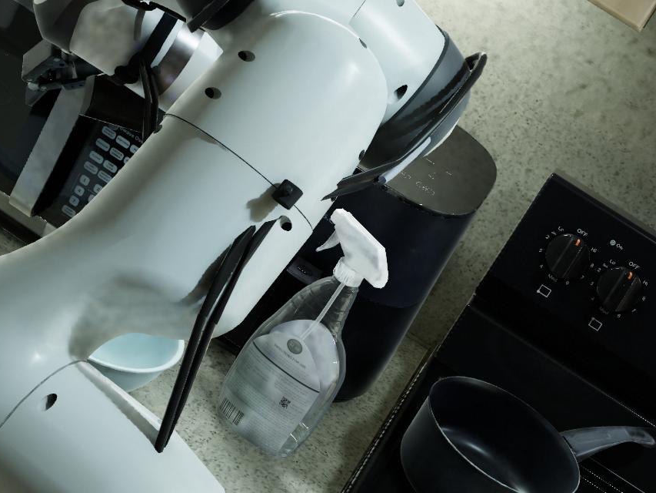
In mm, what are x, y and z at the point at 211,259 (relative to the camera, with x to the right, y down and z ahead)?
(-64, 7, 934)

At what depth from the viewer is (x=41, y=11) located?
1.398 m

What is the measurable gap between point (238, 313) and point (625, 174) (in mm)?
1212

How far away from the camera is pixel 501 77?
209.7cm

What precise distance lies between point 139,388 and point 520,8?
665mm

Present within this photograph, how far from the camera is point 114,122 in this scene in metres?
1.532

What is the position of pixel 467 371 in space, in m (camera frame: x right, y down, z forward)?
(0.173, 0.156, 2.095)

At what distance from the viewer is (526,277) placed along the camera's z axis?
2.016 m

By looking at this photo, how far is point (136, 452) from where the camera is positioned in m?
0.912

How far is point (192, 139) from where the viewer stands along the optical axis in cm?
94.5

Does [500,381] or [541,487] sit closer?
[541,487]

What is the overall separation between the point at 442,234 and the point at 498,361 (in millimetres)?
245

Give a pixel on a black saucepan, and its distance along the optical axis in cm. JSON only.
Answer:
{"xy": [493, 433], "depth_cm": 194.3}

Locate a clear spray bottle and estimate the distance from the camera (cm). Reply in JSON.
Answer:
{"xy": [308, 342], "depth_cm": 180.5}

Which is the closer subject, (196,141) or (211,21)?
(196,141)

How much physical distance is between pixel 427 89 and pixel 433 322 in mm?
1194

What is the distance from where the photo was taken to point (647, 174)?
2082 mm

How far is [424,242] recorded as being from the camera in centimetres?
190.2

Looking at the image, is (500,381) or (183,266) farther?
(500,381)
